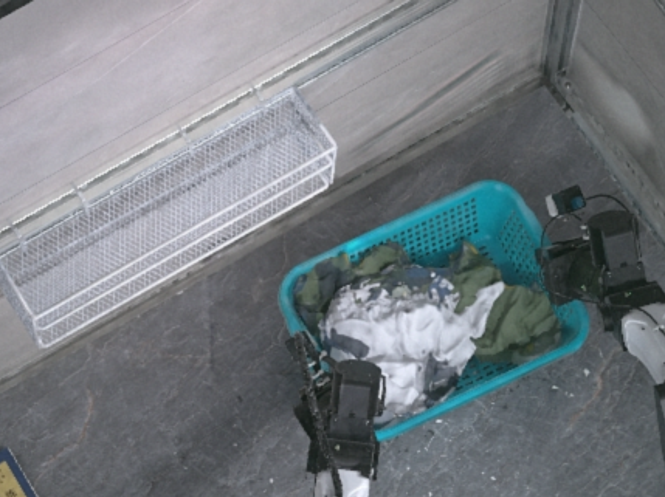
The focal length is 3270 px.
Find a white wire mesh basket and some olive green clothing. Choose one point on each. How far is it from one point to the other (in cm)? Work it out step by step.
White wire mesh basket: at (6, 287), depth ~ 399.5 cm
Olive green clothing: at (473, 273), depth ~ 433.1 cm
Difference in the image plane ~ 59.1 cm
Depth difference = 433.1 - 399.5 = 33.6 cm
Total distance = sqrt(difference in the image plane**2 + depth difference**2) = sqrt(59.1**2 + 33.6**2) = 68.0 cm
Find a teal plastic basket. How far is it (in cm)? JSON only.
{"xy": [507, 200], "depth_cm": 432.7}
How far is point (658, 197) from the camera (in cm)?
448.1
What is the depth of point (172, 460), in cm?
429.8
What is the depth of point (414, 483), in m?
4.285
